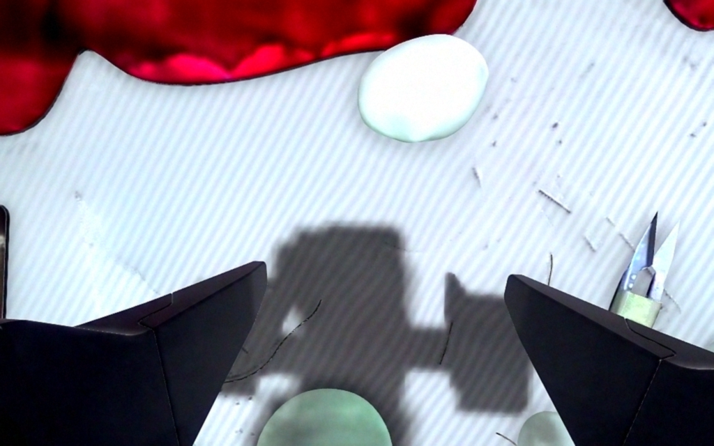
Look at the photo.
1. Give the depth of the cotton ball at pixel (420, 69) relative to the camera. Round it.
14 centimeters
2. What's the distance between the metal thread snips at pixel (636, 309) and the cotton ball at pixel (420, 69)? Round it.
17 centimeters
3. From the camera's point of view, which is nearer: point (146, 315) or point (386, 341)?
point (146, 315)
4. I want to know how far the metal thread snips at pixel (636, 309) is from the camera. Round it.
17 centimeters
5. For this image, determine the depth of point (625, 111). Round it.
17 centimeters
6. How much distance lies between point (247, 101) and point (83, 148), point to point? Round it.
10 centimeters
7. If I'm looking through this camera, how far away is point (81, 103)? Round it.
18 centimeters
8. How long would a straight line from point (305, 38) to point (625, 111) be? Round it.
18 centimeters
